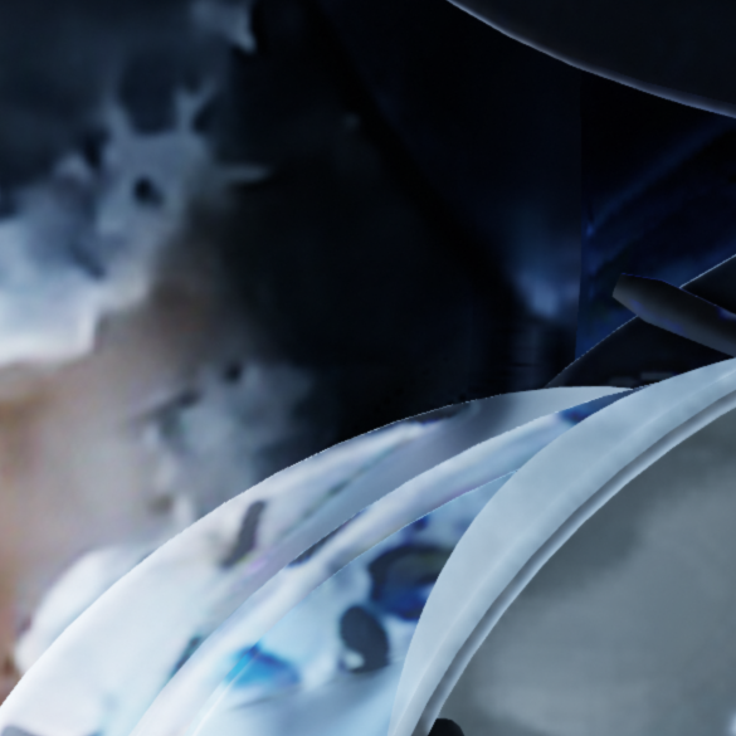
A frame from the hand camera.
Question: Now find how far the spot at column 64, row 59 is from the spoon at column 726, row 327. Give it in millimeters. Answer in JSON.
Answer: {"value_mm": 195}

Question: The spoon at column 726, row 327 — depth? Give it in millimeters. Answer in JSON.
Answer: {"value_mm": 209}

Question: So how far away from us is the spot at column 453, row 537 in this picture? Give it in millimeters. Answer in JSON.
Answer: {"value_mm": 186}

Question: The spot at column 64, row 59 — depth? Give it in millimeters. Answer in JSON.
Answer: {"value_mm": 305}

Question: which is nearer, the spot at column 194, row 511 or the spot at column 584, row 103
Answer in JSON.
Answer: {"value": "spot at column 194, row 511"}

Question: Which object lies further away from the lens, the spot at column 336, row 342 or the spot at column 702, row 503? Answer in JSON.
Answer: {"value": "spot at column 336, row 342"}

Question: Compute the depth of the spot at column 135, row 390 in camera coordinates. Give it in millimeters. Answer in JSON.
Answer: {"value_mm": 319}

